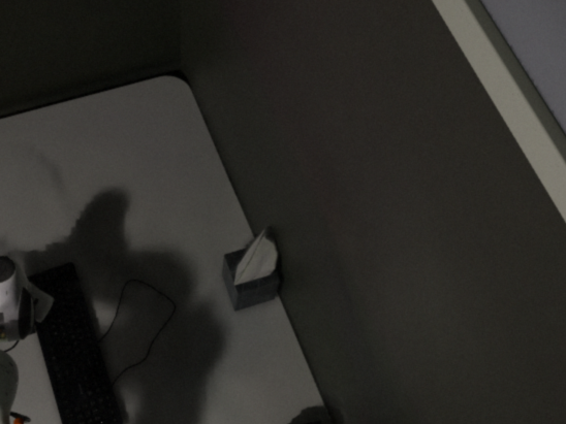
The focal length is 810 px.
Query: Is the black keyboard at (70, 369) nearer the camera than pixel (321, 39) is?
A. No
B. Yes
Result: A. No
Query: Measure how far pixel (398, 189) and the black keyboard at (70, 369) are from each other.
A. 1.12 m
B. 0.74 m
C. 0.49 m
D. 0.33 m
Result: A. 1.12 m
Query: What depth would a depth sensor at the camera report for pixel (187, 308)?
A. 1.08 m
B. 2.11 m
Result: B. 2.11 m
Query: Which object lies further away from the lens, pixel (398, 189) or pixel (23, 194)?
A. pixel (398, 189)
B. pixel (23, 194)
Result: B. pixel (23, 194)
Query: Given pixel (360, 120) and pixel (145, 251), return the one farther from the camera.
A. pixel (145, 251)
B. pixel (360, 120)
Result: A. pixel (145, 251)
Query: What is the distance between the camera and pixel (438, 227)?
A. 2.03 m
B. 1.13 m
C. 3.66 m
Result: B. 1.13 m
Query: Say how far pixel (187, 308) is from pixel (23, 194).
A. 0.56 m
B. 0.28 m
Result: A. 0.56 m
